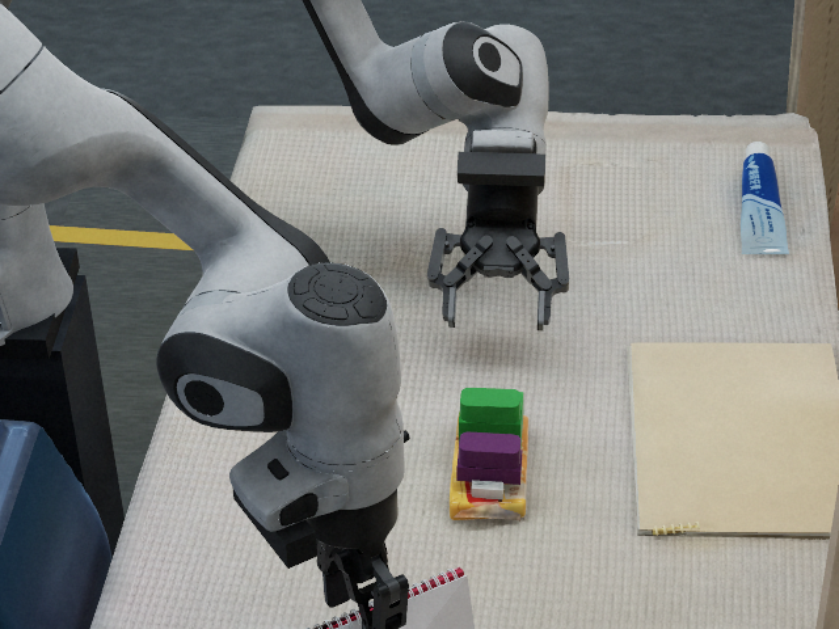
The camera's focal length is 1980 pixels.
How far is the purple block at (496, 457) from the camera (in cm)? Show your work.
Actual span ~ 6.2 cm
Edges: (457, 456), (521, 459)
Apparent span = sqrt((521 - 457)**2 + (459 - 456)**2) = 64 px
Distance = focal length * actual span / apparent span = 1980 * 6.2 / 64 = 191.8 cm
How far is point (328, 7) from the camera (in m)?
2.07
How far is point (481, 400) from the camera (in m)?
1.97
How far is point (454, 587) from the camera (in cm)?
164.5
